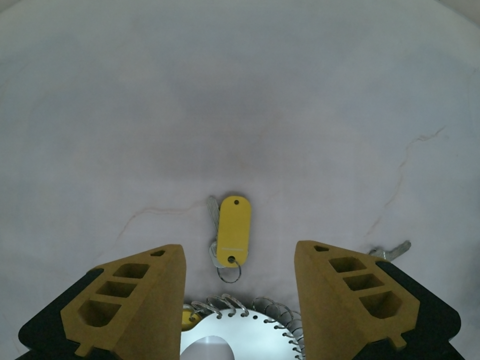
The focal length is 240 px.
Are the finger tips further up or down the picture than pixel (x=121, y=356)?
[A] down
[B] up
[B] up

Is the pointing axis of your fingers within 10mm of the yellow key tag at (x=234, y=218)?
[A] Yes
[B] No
[B] No

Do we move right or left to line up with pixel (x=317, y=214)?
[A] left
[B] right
[B] right

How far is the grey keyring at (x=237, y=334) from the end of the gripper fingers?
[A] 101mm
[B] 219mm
[A] 101mm

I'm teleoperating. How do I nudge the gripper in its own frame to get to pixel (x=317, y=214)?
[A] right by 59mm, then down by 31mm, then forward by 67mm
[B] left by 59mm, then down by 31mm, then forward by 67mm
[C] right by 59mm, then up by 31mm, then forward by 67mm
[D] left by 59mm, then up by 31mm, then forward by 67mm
[A] right by 59mm, then down by 31mm, then forward by 67mm

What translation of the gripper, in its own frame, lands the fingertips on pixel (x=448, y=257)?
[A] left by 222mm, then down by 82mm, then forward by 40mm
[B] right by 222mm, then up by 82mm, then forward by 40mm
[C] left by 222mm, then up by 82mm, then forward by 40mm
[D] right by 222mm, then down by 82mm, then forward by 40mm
[D] right by 222mm, then down by 82mm, then forward by 40mm

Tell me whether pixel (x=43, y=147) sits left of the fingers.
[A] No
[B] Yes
[B] Yes

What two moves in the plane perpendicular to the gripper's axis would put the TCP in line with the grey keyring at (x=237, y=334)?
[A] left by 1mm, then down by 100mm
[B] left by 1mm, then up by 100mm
[A] left by 1mm, then down by 100mm

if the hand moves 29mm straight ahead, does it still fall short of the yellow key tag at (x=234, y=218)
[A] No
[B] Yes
[B] Yes

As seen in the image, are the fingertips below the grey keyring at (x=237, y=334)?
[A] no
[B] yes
[A] no

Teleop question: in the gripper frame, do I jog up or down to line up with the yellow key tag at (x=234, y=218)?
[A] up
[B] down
[B] down

